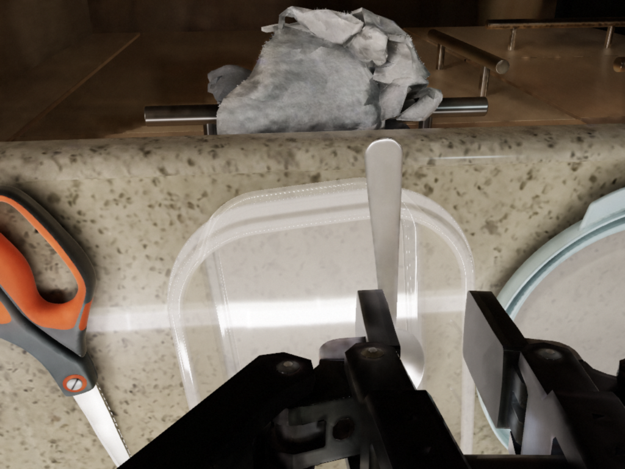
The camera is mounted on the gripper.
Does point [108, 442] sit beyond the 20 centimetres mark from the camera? Yes.
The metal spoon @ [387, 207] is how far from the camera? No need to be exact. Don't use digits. Twenty-three centimetres.
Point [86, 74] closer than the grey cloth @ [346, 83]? No.
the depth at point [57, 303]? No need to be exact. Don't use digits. Thirty centimetres.
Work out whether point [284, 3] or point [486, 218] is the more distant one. Point [284, 3].
